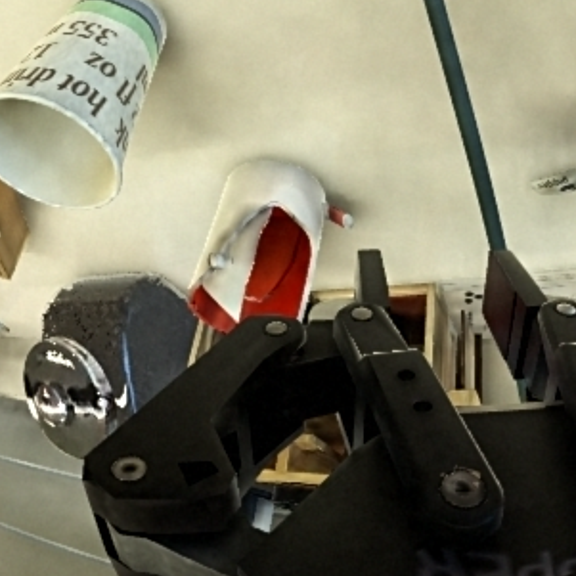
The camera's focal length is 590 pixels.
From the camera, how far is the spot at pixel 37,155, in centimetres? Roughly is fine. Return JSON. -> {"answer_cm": 31}
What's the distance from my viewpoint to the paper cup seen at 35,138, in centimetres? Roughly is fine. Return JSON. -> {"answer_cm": 31}
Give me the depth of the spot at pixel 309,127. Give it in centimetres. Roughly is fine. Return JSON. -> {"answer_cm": 39}
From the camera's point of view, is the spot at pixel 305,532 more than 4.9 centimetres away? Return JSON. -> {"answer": true}
